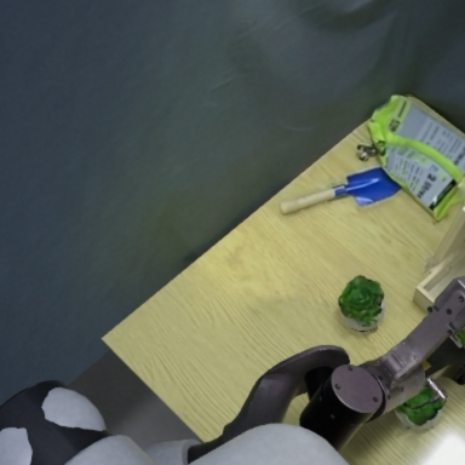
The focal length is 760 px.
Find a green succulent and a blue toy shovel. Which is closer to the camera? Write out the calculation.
Green succulent: at (368, 305), depth ≈ 104.5 cm
Blue toy shovel: at (377, 190), depth ≈ 119.7 cm
Depths: 104.5 < 119.7
Closer: green succulent
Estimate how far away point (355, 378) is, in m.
0.772
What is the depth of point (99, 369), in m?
1.864
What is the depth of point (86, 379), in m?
1.854
